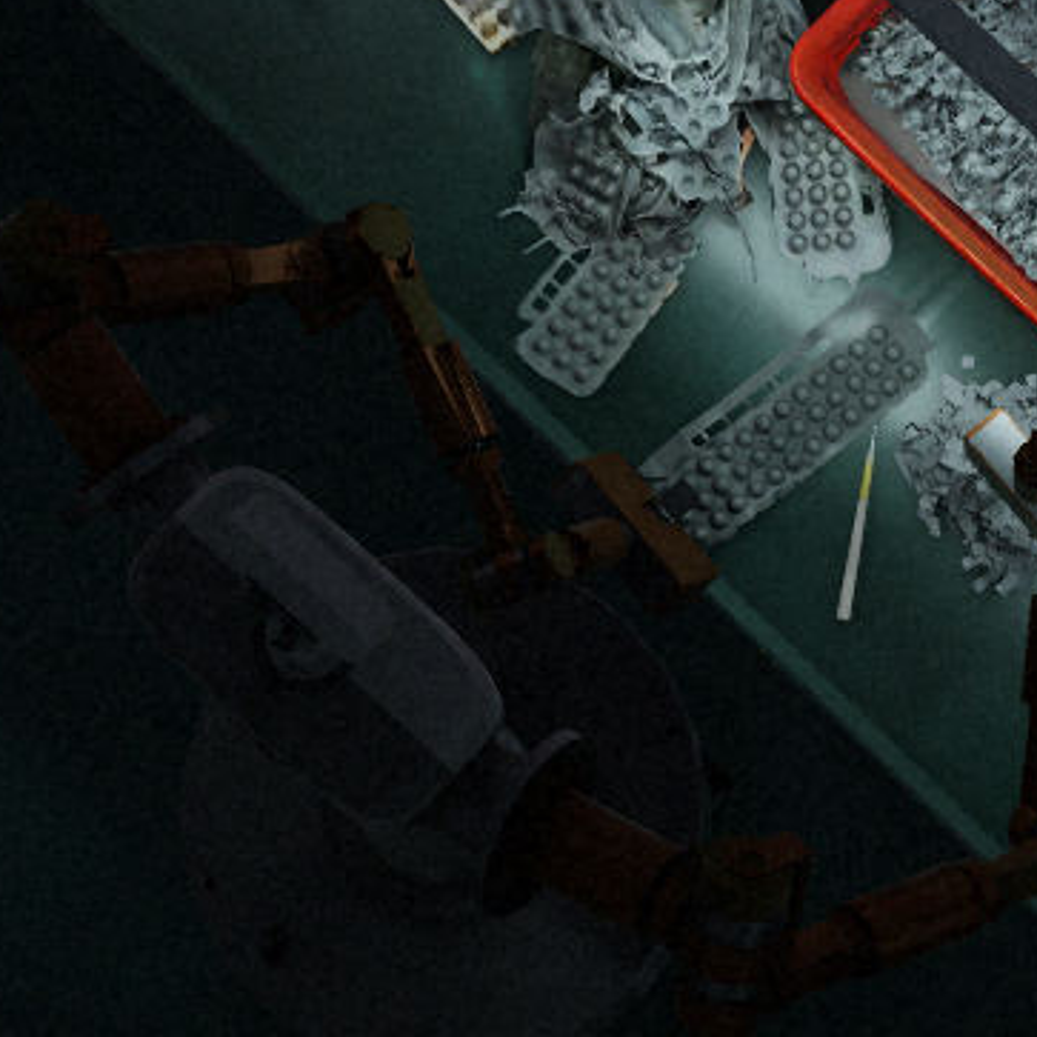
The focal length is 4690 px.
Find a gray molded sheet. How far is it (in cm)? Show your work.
Location: (841, 389)
Opposite edges: (762, 366), (830, 453)
Span in the image = √((830 − 762)² + (453 − 366)²) = 110 px
True span ≈ 10.8 cm
Depth = focal length × true span ÷ span in the image = 4690 × 10.8 ÷ 110 = 460.5 cm
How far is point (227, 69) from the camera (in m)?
4.601
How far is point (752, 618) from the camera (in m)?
4.457
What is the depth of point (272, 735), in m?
3.818
